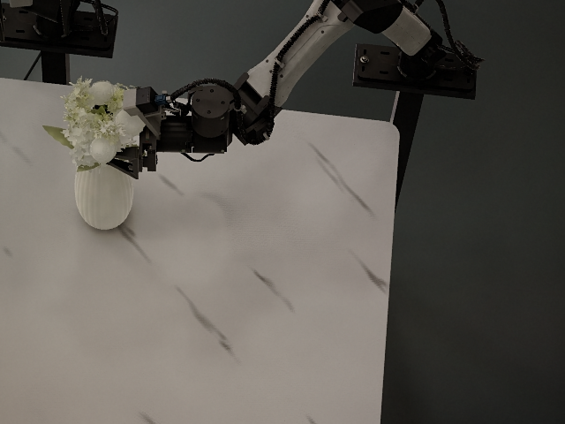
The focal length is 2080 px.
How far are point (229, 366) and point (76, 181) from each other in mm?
379

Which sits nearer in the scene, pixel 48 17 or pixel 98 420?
pixel 98 420

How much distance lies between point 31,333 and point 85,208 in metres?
0.216

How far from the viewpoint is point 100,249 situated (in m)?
3.358

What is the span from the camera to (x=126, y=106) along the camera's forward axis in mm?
3081

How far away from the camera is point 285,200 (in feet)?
11.247

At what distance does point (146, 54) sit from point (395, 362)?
86.6 centimetres

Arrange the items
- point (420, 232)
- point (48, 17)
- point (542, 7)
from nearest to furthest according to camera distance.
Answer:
point (48, 17), point (420, 232), point (542, 7)

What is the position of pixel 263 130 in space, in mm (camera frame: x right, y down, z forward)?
(-29, -125, 3181)

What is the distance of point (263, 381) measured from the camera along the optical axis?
326.4cm

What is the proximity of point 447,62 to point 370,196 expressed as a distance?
29.1cm

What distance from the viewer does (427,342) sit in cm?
416.7

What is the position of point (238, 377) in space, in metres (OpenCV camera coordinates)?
(-0.069, 0.260, 3.264)

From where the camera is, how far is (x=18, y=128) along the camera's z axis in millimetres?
3459

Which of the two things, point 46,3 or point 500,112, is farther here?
point 500,112

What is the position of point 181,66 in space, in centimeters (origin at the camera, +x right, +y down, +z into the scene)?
(-21.5, -30.9, 442.3)

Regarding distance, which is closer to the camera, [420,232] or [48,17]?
[48,17]

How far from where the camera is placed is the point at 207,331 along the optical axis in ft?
10.825

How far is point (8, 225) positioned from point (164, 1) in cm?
124.2

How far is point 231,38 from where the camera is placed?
446.9 cm

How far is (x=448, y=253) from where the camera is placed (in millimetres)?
4266

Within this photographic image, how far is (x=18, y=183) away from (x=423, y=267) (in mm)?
1117

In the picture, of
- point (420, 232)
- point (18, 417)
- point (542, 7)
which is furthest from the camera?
point (542, 7)
